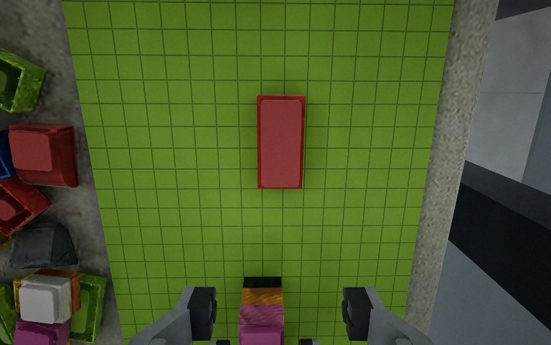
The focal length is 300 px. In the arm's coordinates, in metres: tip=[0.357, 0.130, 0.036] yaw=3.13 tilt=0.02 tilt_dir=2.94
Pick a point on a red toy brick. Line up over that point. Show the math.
Red toy brick: at (278, 173)
Spot straight below the gripper: (275, 216)
Gap right in the image ≈ 0.001 m
Gap up in the image ≈ 0.043 m
Image right, in the arm's axes = (cos(yaw), sin(yaw)) = (cos(3.13), sin(3.13)) = (-1.000, 0.012)
Image up, in the arm's axes = (-sin(yaw), cos(yaw)) = (-0.012, -1.000)
Move = gap right × image right + gap up × image up = 0.001 × (-1.000, 0.012) + 0.043 × (-0.012, -1.000) = (-0.002, -0.043) m
New position = tip + move = (0.357, 0.130) + (-0.002, -0.043) = (0.355, 0.087) m
Distance to move = √((-0.002)² + (-0.043)²) = 0.043 m
Lined up before the move (within 0.02 m)? 0.043 ≥ 0.02, so no
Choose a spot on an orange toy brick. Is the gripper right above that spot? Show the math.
Orange toy brick: at (265, 298)
Spot straight below the gripper: (275, 216)
Gap right in the image ≈ -0.008 m
Gap up in the image ≈ -0.056 m
Image right, in the arm's axes = (cos(yaw), sin(yaw)) = (cos(3.13), sin(3.13)) = (-1.000, 0.012)
Image up, in the arm's axes = (-sin(yaw), cos(yaw)) = (-0.012, -1.000)
Move = gap right × image right + gap up × image up = -0.008 × (-1.000, 0.012) + (-0.056) × (-0.012, -1.000) = (0.009, 0.056) m
New position = tip + move = (0.357, 0.130) + (0.009, 0.056) = (0.366, 0.186) m
Distance to move = √(0.009² + 0.056²) = 0.057 m
Lined up (within 0.02 m)? 0.057 ≥ 0.02, so no
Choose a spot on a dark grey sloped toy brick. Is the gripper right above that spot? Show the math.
Dark grey sloped toy brick: at (32, 238)
Spot straight below the gripper: (275, 216)
Gap right in the image ≈ -0.189 m
Gap up in the image ≈ -0.013 m
Image right, in the arm's axes = (cos(yaw), sin(yaw)) = (cos(3.13), sin(3.13)) = (-1.000, 0.012)
Image up, in the arm's axes = (-sin(yaw), cos(yaw)) = (-0.012, -1.000)
Move = gap right × image right + gap up × image up = -0.189 × (-1.000, 0.012) + (-0.013) × (-0.012, -1.000) = (0.189, 0.011) m
New position = tip + move = (0.357, 0.130) + (0.189, 0.011) = (0.546, 0.141) m
Distance to move = √(0.189² + 0.011²) = 0.189 m
Lined up (within 0.02 m)? 0.189 ≥ 0.02, so no
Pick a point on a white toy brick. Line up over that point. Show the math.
White toy brick: at (52, 285)
Spot straight below the gripper: (275, 216)
Gap right in the image ≈ -0.165 m
Gap up in the image ≈ -0.040 m
Image right, in the arm's axes = (cos(yaw), sin(yaw)) = (cos(3.13), sin(3.13)) = (-1.000, 0.012)
Image up, in the arm's axes = (-sin(yaw), cos(yaw)) = (-0.012, -1.000)
Move = gap right × image right + gap up × image up = -0.165 × (-1.000, 0.012) + (-0.040) × (-0.012, -1.000) = (0.165, 0.038) m
New position = tip + move = (0.357, 0.130) + (0.165, 0.038) = (0.522, 0.168) m
Distance to move = √(0.165² + 0.038²) = 0.169 m
Lined up before the move (within 0.02 m)? 0.169 ≥ 0.02, so no
